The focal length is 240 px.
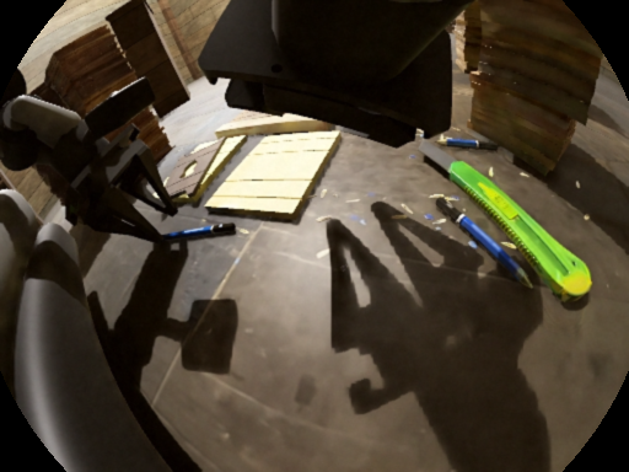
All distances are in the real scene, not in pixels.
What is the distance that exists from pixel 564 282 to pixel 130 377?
1.111 feet

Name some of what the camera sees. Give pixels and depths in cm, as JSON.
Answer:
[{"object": "grooved panel", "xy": [176, 188], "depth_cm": 27.2}, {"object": "green utility knife", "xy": [489, 196], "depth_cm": 14.7}, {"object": "blue pen", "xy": [218, 230], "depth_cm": 20.8}]

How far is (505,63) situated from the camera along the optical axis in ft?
0.402

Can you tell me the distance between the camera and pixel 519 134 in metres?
0.164

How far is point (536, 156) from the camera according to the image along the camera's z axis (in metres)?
0.156

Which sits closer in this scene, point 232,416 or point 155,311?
point 232,416

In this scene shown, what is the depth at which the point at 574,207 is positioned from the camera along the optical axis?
12.3cm

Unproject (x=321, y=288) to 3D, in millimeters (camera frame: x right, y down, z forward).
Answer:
(4, 34, 152)

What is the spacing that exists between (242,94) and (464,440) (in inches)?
8.10

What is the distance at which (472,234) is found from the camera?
5.53 inches

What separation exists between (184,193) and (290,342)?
0.764ft

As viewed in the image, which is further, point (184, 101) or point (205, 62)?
point (184, 101)

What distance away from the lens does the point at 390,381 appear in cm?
10.5

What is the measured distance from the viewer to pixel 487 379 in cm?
8.7

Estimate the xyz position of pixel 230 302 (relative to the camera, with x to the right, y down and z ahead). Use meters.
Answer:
(-0.062, 0.049, 0.162)

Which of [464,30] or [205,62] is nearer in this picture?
[205,62]

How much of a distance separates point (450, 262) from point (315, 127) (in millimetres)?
240

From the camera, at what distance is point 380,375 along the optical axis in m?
0.109
